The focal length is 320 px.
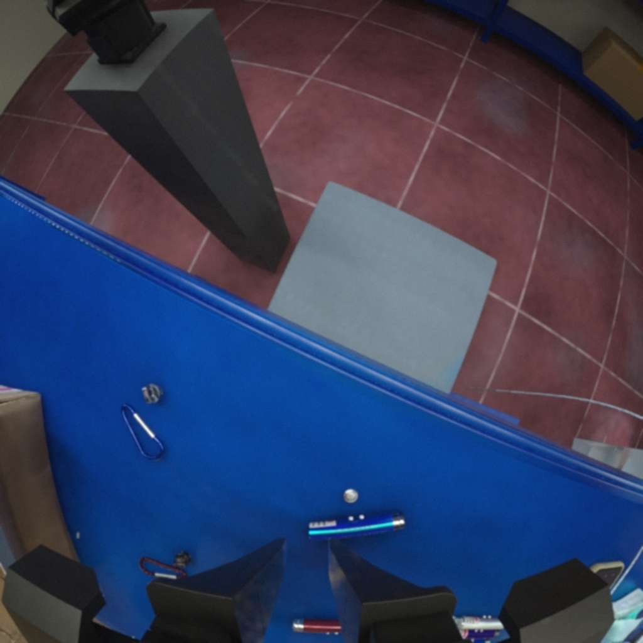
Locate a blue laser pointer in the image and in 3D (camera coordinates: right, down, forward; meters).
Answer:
(387,523), at (0.042, 0.129, 0.172)

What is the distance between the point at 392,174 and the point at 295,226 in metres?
0.43

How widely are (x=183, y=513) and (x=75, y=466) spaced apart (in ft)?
0.34

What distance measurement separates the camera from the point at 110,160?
1.13 meters

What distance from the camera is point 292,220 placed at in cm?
110.3

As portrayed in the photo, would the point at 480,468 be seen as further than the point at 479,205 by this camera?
No

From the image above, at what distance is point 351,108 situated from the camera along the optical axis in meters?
1.13

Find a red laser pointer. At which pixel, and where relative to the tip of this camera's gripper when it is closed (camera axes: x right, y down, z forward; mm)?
(311, 626), offset (-1, 130, 37)

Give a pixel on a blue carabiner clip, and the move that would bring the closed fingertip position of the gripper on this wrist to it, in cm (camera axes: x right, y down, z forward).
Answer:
(137, 443), offset (-12.1, -2.4, 5.5)

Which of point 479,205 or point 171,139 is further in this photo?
point 479,205

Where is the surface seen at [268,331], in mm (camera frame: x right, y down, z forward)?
(-33, 6, 193)

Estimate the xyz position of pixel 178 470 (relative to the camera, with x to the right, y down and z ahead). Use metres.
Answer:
(-0.098, 0.102, 0.186)

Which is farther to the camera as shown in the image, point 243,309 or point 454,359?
point 454,359

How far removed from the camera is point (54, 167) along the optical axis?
3.731ft

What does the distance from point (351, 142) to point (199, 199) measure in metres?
0.85

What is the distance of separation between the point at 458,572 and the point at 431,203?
117.2cm

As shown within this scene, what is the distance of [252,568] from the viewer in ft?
0.28

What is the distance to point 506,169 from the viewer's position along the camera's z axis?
1.11 metres

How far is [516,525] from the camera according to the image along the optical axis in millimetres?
181

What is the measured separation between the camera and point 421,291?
0.58 meters
